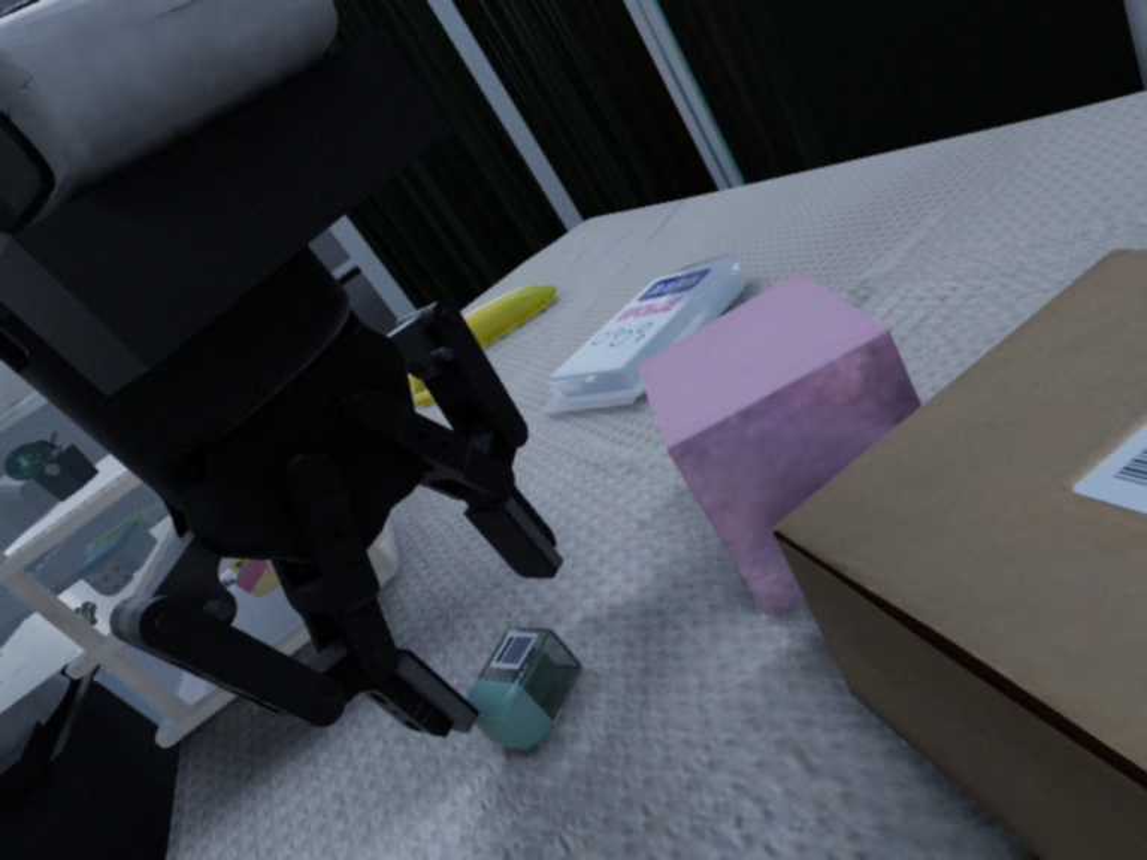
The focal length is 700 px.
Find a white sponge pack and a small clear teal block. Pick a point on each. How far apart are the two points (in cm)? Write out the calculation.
White sponge pack: at (601, 365), depth ≈ 42.7 cm
Small clear teal block: at (527, 660), depth ≈ 23.8 cm
Gap in the image plane ≈ 12.2 cm
Depth gap = 42.7 − 23.8 = 18.9 cm
Total distance = √(gap in the image plane² + depth gap²) = √(12.2² + 18.9²) = 22.5 cm
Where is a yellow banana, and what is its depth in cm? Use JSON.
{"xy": [530, 299], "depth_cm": 69.7}
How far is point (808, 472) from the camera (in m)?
0.205
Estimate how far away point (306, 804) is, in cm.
28.1
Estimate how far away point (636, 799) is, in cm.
19.9
